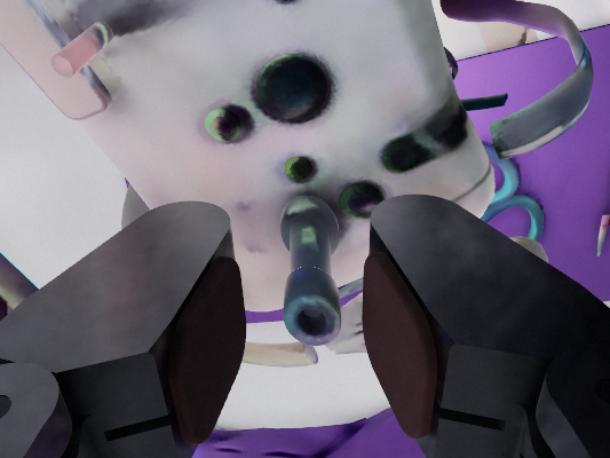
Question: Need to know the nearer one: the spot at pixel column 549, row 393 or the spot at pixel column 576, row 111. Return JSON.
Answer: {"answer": "spot at pixel column 549, row 393"}

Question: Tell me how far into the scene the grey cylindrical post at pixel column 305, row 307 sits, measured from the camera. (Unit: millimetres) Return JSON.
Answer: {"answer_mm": 120}

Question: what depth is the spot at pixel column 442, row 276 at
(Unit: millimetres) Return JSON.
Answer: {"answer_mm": 102}

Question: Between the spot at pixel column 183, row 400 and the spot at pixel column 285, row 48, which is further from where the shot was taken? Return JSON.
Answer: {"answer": "spot at pixel column 285, row 48"}

